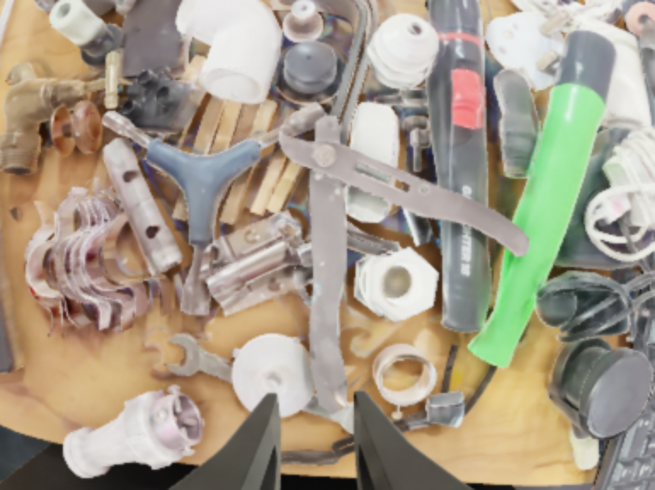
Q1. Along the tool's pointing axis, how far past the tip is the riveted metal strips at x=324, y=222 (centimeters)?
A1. 8.8 cm

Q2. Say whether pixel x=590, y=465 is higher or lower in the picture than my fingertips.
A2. lower

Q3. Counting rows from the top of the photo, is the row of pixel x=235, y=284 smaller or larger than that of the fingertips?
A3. smaller

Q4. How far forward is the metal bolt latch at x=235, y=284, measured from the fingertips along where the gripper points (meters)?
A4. 0.087 m

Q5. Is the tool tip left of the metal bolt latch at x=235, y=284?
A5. no

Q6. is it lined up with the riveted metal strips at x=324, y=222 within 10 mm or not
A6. no

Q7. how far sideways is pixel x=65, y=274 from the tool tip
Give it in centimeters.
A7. 13.6 cm left

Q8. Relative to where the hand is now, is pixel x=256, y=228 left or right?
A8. left

